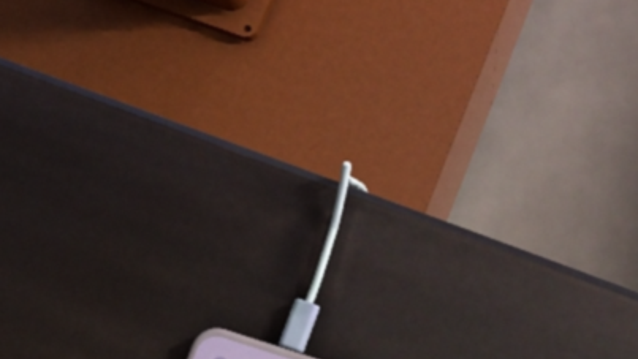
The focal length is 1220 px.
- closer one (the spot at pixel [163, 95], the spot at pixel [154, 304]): spot at pixel [154, 304]
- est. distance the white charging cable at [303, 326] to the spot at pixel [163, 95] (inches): 24
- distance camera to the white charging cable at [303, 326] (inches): 19
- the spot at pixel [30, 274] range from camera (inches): 20
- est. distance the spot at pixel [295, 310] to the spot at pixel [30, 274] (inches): 4
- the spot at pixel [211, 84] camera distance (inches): 41
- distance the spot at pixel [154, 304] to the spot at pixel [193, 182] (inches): 2
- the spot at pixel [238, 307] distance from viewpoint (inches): 20
